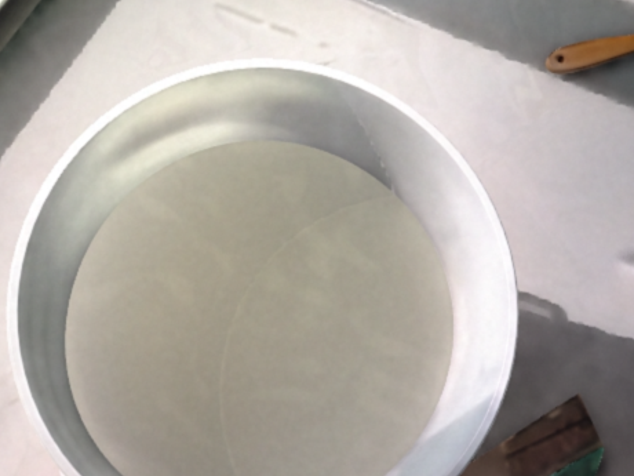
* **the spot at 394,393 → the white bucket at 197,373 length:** 11.6 centimetres.
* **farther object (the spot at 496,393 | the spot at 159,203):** The spot at 159,203.
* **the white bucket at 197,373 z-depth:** 51.9 centimetres.
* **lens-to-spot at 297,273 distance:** 53.9 centimetres.
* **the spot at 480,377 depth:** 46.9 centimetres.
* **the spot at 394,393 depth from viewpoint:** 52.8 centimetres.
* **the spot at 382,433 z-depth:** 52.2 centimetres.
